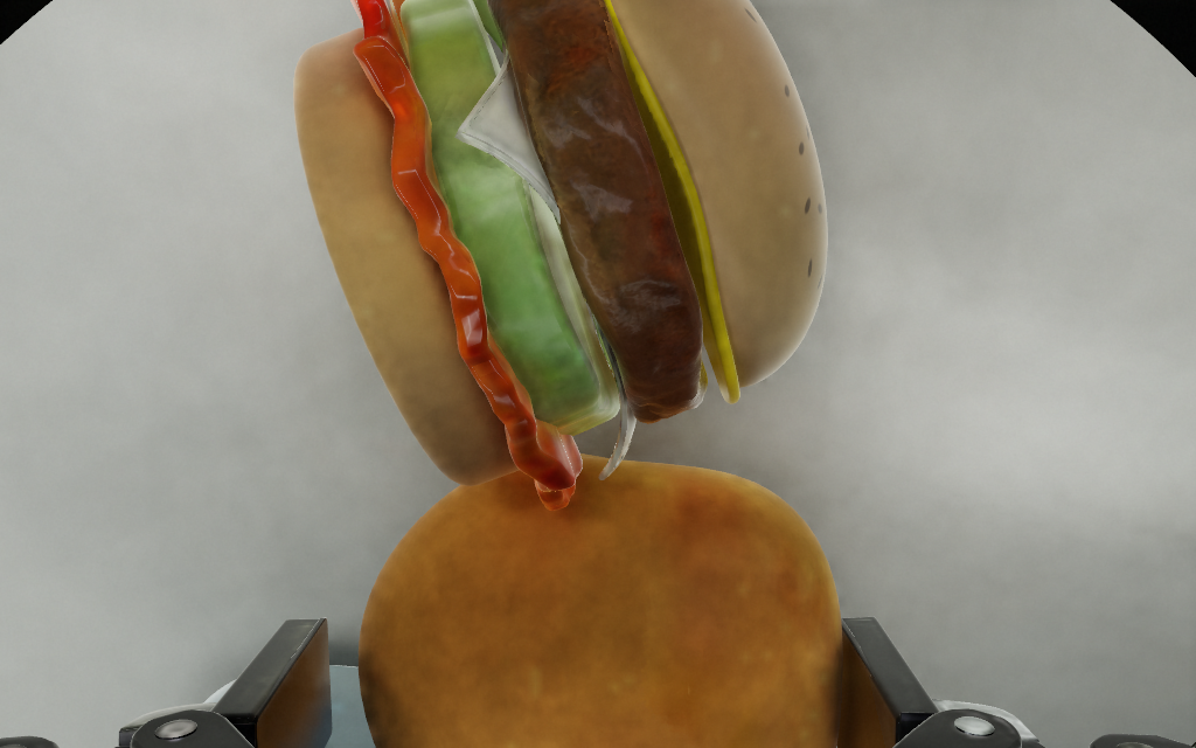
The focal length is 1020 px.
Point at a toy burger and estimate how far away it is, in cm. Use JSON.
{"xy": [485, 303], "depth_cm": 11.8}
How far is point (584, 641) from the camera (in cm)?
14.2
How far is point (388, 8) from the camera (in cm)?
12.8
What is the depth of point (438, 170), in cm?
11.8
